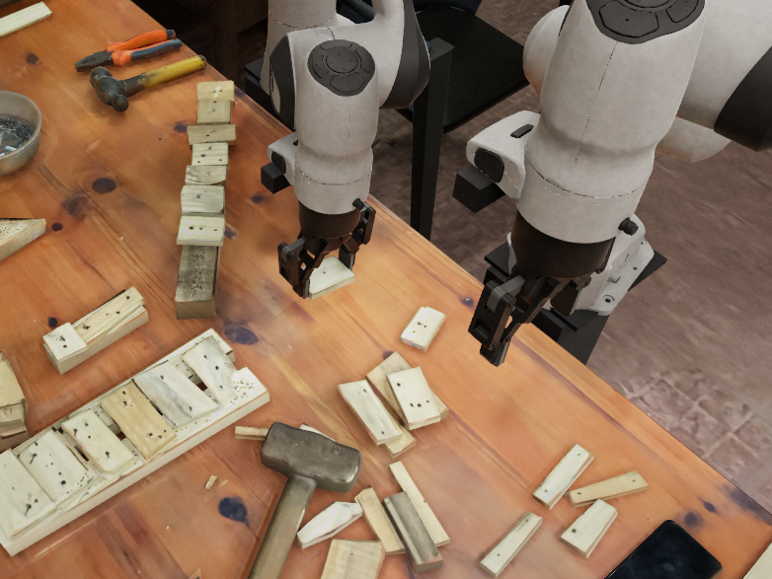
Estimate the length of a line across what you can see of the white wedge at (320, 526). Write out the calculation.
Real size ≈ 8.2 cm
Edges: (299, 541), (355, 503)
Size in the image = √((355 - 299)² + (541 - 503)²) = 68 px
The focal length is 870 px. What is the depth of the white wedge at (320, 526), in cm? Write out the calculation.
Depth = focal length · real size / size in the image = 870 · 8.2 / 68 = 104.9 cm
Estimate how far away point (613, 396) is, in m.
1.122
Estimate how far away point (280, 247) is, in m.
1.044
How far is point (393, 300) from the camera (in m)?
1.218
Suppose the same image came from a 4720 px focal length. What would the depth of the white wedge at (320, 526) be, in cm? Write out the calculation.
Depth = focal length · real size / size in the image = 4720 · 8.2 / 68 = 569.2 cm
